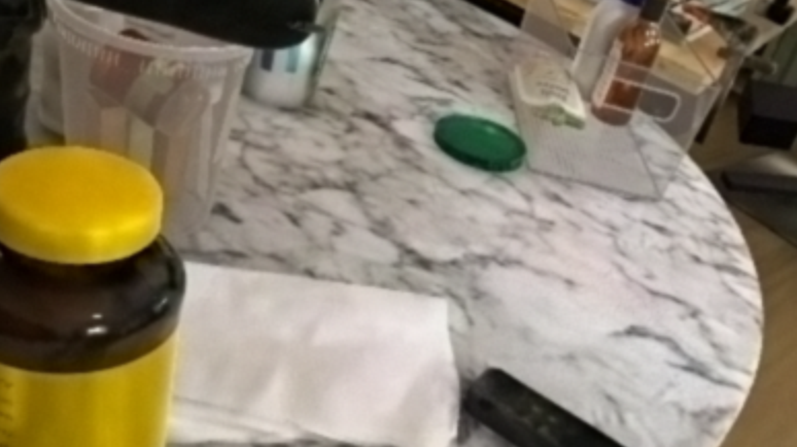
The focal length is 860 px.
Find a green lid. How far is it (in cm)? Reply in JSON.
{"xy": [484, 141], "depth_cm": 80.7}
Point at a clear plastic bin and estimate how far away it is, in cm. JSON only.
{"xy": [565, 124], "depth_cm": 77.9}
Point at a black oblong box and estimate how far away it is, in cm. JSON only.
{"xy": [557, 437], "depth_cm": 48.9}
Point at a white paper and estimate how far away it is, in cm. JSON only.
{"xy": [347, 382], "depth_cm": 49.2}
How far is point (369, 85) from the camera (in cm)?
85.2
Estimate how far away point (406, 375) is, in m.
0.51
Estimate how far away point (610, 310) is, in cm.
65.4
